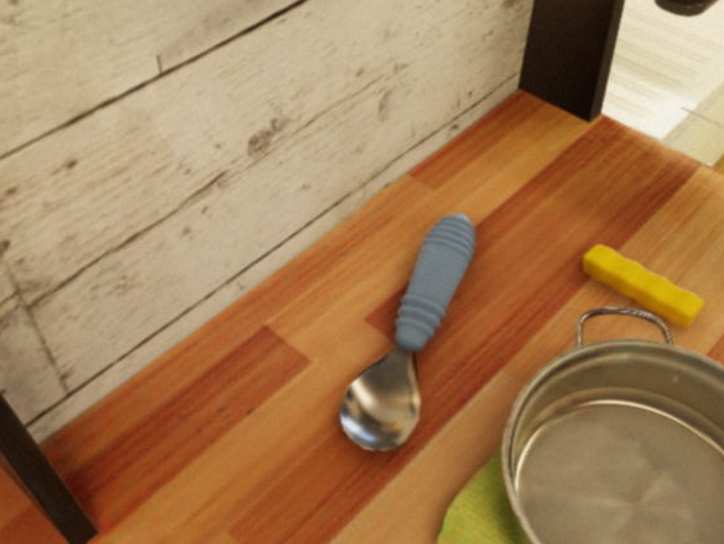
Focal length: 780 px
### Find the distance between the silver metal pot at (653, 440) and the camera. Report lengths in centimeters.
That's 28.0 cm.

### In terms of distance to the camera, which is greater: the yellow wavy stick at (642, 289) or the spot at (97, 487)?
The yellow wavy stick at (642, 289), by depth.

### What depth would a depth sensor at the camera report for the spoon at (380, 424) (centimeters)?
About 29.5 cm from the camera.

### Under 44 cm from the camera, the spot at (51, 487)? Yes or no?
Yes

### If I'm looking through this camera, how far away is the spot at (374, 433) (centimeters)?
Depth: 29.0 cm.

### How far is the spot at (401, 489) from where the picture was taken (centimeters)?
The camera is 27.9 cm from the spot at (401, 489).

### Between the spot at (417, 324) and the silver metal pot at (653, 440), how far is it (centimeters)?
The distance is about 9.8 cm.

